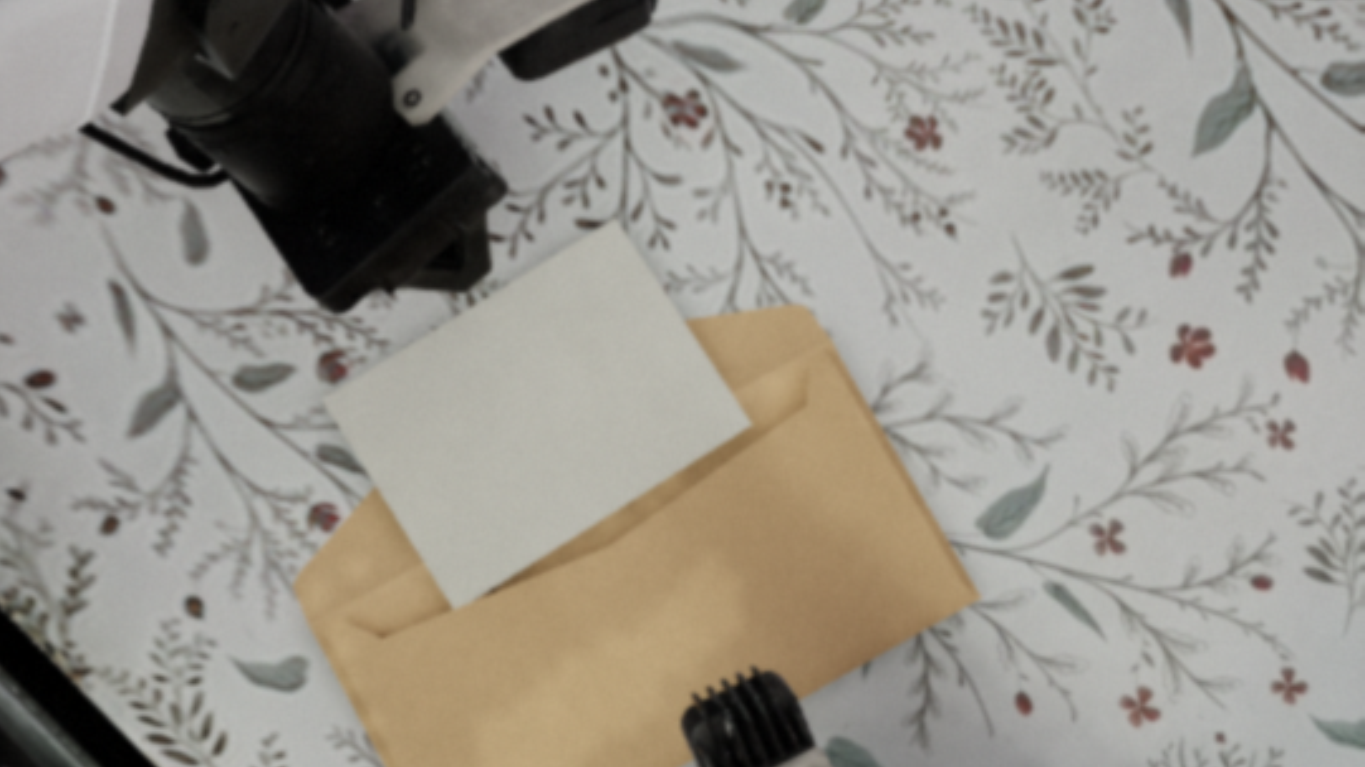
What's the actual width of the white letter?
129 millimetres
